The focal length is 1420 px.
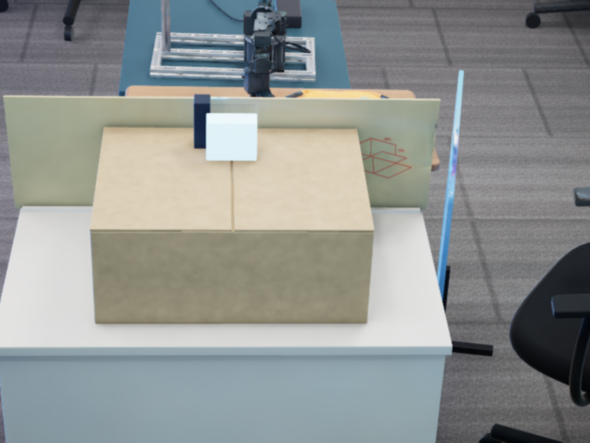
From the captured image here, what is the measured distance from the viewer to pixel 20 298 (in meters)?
2.65

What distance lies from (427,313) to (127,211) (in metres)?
0.59

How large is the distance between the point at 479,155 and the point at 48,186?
1.93 metres

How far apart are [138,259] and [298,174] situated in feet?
1.16

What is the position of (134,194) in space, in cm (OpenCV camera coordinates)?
(-29.1, -4.8, 257.3)

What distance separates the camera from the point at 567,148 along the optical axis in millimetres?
4524

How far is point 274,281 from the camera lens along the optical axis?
2.55m

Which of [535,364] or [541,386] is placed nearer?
[535,364]

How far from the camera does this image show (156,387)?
2.59 metres

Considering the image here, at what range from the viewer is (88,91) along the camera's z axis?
4740 millimetres

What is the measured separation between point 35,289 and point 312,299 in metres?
0.53

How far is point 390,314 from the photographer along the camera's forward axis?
2641 mm

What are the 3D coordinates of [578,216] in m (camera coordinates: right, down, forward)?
(0.837, -0.015, 4.179)

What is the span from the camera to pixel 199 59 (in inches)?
131.29

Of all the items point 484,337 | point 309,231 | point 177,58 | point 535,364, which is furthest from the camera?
point 484,337

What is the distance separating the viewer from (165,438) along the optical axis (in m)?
2.66

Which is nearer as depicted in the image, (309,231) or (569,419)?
(309,231)
